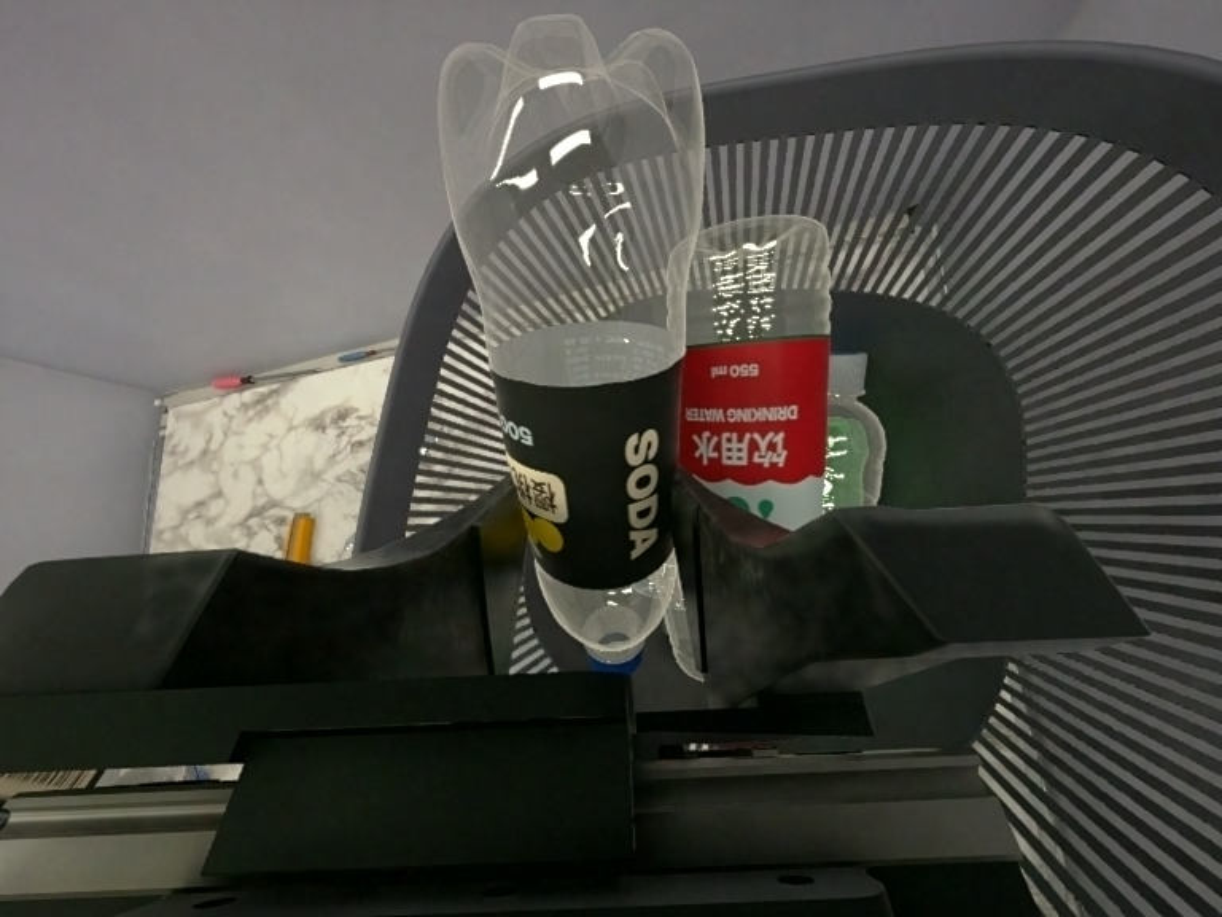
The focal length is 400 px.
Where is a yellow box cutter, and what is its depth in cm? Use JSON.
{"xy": [301, 526], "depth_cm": 54.0}
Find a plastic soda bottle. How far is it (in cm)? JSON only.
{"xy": [611, 195], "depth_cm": 7.8}
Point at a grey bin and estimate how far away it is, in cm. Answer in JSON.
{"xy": [1065, 89], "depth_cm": 10.3}
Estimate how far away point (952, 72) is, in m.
0.108
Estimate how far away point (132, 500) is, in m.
0.696
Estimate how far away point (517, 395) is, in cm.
10.9
